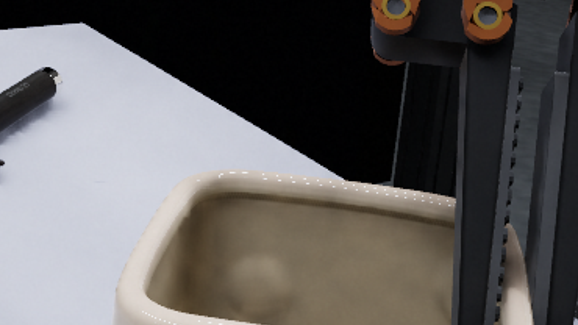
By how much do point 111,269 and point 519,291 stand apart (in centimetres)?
28.8

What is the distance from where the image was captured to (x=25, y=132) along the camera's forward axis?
64.0cm

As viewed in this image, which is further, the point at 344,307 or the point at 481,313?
the point at 344,307

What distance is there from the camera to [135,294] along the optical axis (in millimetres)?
219

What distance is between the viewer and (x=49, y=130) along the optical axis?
2.117 feet

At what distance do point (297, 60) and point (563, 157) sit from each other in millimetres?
1664

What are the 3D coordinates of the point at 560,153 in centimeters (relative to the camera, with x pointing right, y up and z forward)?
(5.6, 0.2, 23.9)

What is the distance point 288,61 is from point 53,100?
1.209 metres

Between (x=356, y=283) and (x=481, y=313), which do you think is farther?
(x=356, y=283)

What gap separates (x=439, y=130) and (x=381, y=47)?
1.598 metres

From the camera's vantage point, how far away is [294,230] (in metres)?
0.287

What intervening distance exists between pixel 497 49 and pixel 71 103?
47.8 cm

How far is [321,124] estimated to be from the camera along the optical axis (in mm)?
1979

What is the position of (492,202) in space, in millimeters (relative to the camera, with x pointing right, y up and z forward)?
(42, -8, 238)

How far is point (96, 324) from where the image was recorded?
17.82 inches

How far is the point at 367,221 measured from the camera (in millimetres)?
283

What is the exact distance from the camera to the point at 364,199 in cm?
28.0

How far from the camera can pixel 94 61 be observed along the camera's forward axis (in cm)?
76.7

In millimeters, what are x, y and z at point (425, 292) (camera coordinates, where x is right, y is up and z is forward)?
(34, -33, 288)

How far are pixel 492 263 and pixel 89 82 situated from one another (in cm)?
52.3
